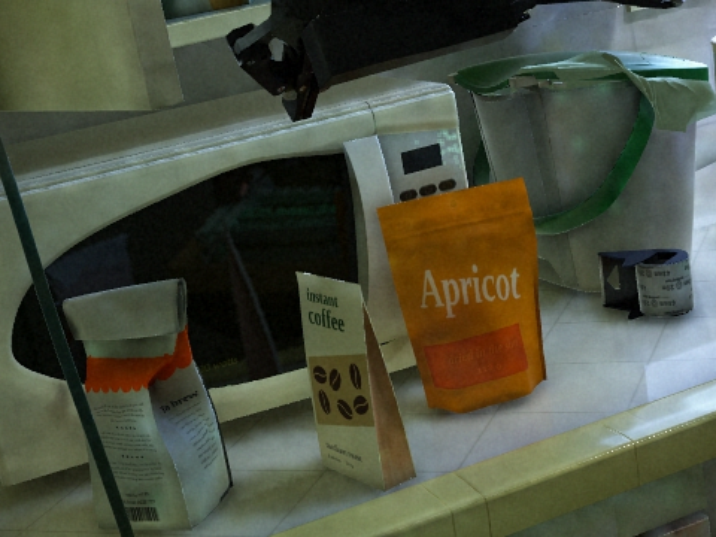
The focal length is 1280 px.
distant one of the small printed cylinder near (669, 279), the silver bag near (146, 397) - The small printed cylinder.
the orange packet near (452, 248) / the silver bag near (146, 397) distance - 28 centimetres.
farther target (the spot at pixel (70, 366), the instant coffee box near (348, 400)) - The instant coffee box near (348, 400).
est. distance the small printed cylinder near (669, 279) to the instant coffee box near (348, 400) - 39 centimetres.
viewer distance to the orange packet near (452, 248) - 106 centimetres.
